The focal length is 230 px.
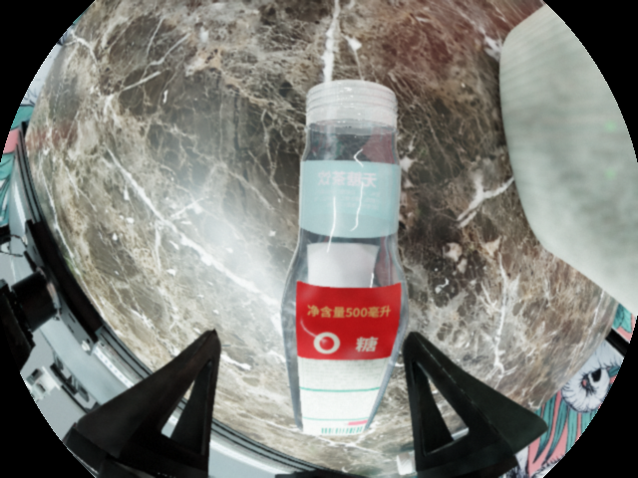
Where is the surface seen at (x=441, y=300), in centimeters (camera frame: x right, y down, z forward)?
(8.8, 4.4, 14.2)

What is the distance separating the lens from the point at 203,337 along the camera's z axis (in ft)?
0.28

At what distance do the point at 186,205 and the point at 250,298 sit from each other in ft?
0.25

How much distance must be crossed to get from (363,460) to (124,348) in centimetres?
40.0

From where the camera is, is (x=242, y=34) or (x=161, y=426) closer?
(x=161, y=426)

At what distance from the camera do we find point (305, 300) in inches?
3.18

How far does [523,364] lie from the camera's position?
0.17m

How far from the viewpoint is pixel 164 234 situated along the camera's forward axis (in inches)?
5.29

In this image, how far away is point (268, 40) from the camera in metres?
0.10

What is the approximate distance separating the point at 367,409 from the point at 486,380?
7.85 inches

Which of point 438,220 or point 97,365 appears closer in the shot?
point 438,220

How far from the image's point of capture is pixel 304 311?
81 millimetres

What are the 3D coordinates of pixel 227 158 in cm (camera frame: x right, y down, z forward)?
(-5.3, -4.7, 11.9)

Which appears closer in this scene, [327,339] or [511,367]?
[327,339]

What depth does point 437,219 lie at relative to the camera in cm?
12.5

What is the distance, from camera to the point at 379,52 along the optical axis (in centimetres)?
9.7

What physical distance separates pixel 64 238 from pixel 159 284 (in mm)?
175
